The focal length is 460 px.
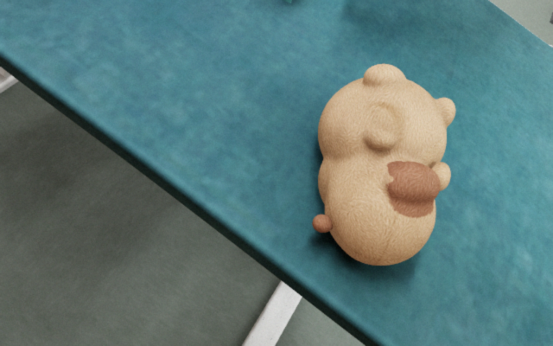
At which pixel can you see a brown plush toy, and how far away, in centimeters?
[390,201], 42.8 centimeters

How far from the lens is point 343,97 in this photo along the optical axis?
0.494 m

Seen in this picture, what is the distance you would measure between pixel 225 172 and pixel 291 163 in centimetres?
8.1

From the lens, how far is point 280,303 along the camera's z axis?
1206 mm

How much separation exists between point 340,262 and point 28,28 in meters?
0.428

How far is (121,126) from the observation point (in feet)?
1.594

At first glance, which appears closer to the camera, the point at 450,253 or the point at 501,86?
the point at 450,253

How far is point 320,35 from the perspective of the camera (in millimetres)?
664

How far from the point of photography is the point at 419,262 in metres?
0.525

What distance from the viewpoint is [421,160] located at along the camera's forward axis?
1.559 ft

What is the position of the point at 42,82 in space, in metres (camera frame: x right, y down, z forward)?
(-0.246, -0.095, 0.482)

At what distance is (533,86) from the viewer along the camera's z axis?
2.565 feet

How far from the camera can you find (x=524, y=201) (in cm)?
63.3

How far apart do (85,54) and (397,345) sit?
46.0cm

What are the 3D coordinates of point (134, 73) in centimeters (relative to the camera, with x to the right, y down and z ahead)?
(-16.3, -11.3, 52.5)

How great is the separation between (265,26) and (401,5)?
0.274m

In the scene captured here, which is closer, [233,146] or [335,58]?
[233,146]

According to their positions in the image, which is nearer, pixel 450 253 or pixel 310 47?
pixel 450 253
